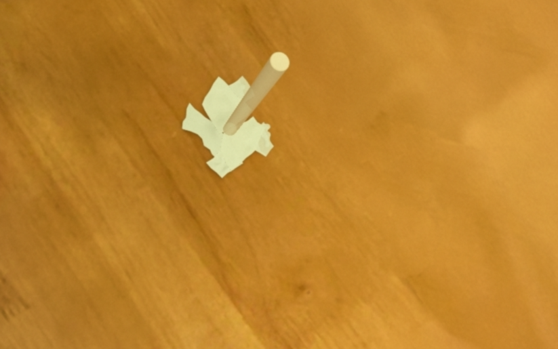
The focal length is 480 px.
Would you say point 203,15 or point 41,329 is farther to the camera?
point 203,15

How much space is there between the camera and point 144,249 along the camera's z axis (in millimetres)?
245

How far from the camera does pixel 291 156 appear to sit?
0.840ft

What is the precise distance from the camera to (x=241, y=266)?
24.7 cm

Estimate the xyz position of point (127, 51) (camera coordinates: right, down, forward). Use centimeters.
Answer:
(-8.1, -6.6, 25.8)

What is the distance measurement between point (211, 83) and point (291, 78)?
0.144 ft

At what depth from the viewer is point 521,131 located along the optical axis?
266 millimetres

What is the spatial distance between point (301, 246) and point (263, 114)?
7.4 cm

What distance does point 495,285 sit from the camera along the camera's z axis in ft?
0.832

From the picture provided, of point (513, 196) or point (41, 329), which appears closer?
point (41, 329)

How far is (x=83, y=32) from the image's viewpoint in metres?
0.258

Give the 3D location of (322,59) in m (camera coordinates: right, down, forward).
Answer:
(0.024, -0.064, 0.264)

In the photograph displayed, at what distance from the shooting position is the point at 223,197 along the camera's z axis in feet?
0.823

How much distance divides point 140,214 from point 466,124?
0.603 feet

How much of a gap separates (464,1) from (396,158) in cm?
10.4

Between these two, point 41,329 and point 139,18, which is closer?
point 41,329

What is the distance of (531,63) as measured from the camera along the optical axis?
0.893 feet

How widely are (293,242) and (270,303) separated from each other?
0.033m

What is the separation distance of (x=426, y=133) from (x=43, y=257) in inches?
8.25

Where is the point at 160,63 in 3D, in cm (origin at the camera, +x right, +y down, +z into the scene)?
(-6.4, -6.0, 25.8)

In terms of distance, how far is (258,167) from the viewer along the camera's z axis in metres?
0.254
